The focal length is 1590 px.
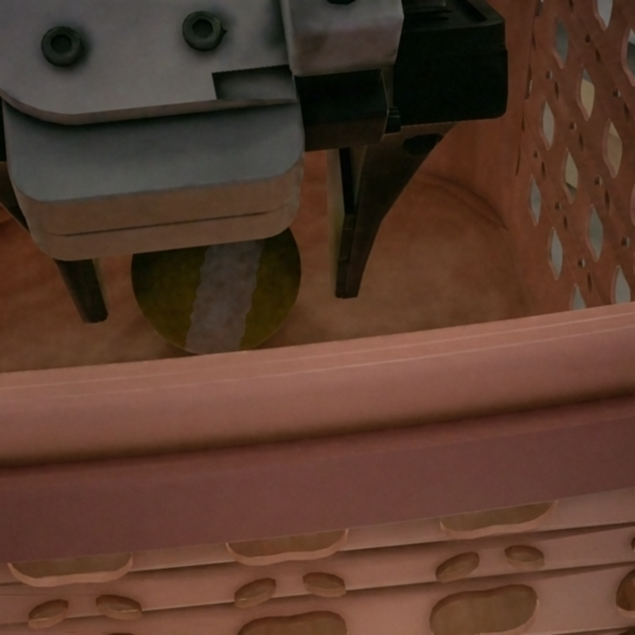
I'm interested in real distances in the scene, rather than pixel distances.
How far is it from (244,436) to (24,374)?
21 mm

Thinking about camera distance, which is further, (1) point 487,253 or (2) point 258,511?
(1) point 487,253

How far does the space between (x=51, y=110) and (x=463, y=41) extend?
90mm

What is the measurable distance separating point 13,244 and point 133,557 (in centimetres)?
27.8

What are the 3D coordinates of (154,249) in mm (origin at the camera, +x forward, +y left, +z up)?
(240, 25, 10)

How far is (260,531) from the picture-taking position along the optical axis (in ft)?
0.50

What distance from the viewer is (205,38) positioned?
220 mm

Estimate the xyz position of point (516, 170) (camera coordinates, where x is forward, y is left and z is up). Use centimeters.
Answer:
(41.9, -5.2, 3.9)

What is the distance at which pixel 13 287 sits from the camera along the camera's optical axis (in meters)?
0.42

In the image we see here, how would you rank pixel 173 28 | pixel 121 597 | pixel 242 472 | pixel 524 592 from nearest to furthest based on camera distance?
pixel 242 472, pixel 121 597, pixel 173 28, pixel 524 592

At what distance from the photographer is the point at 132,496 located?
0.480ft

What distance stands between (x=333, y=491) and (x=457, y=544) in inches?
1.42

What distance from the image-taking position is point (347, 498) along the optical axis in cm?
15.0

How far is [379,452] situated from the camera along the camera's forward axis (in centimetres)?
14.7

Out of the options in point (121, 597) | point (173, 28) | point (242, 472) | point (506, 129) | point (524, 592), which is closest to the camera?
point (242, 472)

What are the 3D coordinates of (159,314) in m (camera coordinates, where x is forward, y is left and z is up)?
(0.380, 0.038, 0.001)

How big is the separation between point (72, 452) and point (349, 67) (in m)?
0.09

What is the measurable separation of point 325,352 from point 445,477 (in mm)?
17

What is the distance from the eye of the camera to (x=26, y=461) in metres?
0.15

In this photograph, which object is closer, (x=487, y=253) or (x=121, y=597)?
(x=121, y=597)

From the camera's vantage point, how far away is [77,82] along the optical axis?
0.721ft

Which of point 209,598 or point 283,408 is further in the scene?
point 209,598

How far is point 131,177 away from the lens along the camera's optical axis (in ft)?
0.72
